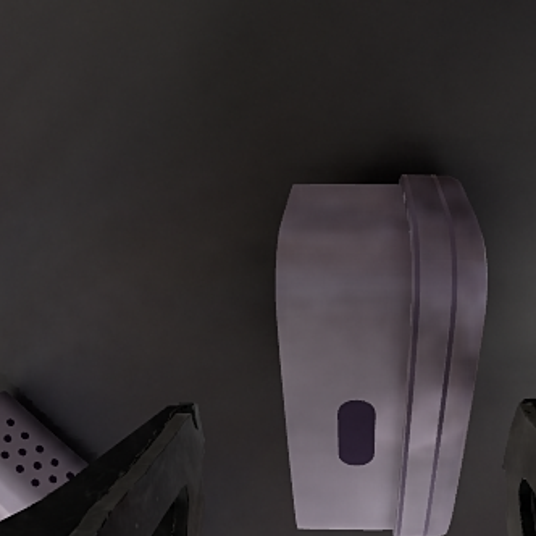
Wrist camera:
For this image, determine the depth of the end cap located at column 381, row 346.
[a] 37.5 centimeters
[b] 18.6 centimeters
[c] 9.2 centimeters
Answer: c
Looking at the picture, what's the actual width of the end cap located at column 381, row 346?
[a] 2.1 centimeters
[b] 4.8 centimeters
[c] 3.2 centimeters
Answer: c
